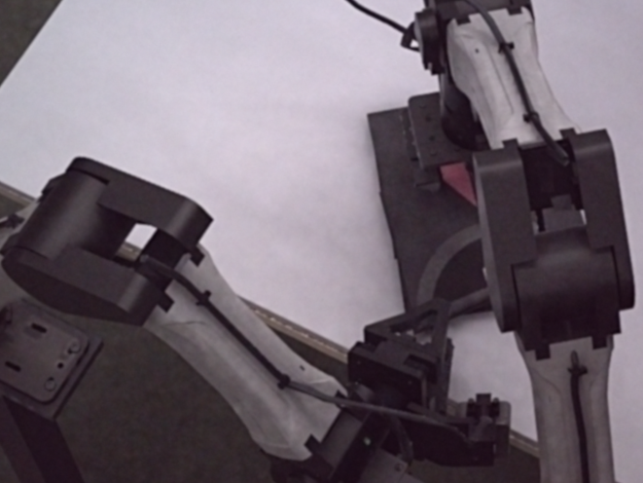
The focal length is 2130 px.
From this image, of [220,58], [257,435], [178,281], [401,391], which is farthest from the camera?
[220,58]

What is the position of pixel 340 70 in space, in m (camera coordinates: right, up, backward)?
(0.017, 0.153, -1.910)

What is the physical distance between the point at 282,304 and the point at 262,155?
14.6 cm

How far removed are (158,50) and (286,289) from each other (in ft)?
0.885

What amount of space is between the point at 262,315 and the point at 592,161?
0.498 m

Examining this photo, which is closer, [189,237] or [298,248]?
[189,237]

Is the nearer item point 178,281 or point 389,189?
point 178,281

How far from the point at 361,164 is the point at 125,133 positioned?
0.213 metres

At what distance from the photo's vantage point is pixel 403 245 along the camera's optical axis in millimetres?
1804

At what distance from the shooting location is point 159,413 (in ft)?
8.055

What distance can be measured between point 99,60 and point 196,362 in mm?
527

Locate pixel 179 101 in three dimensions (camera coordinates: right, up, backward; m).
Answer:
(-0.127, 0.125, -1.904)

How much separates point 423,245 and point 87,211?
433mm

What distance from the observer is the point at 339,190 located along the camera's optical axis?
1.856 meters

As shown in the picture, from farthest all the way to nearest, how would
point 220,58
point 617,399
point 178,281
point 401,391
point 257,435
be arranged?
1. point 220,58
2. point 617,399
3. point 401,391
4. point 257,435
5. point 178,281

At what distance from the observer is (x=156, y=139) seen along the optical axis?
188.8 cm

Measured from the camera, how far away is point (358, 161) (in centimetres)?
186.8

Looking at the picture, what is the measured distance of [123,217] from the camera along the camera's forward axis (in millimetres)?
1462

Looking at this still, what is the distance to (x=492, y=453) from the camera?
1.617m

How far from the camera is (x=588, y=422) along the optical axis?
146.9 cm

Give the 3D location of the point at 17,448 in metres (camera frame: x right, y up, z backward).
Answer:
(-0.291, -0.197, -2.029)

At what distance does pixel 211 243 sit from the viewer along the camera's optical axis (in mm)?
1840

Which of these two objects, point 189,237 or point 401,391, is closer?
point 189,237
